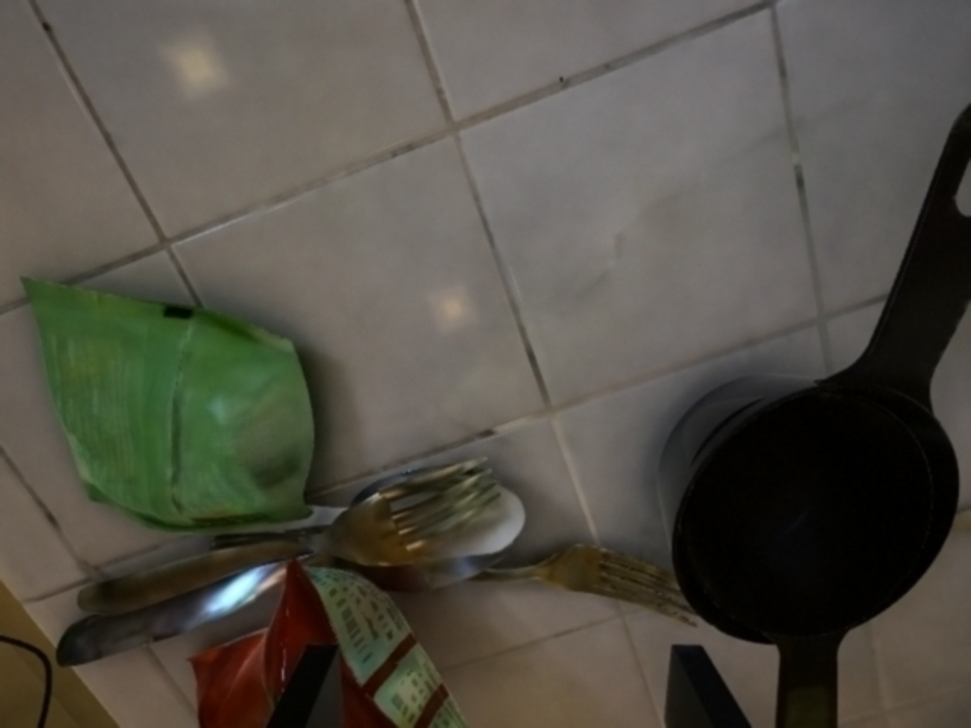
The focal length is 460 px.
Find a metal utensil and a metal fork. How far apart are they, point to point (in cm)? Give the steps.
Metal utensil: pixel (226, 590), depth ≈ 19.6 cm
Metal fork: pixel (580, 566), depth ≈ 20.7 cm
Gap across the image ≈ 15.3 cm
Depth gap = 20.7 − 19.6 = 1.1 cm
Distance = √(gap across the image² + depth gap²) = √(15.3² + 1.1²) = 15.3 cm
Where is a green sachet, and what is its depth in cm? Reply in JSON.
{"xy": [149, 411], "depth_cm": 15.9}
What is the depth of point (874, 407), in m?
0.144
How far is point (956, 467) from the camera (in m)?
0.147
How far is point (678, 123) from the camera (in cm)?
16.0
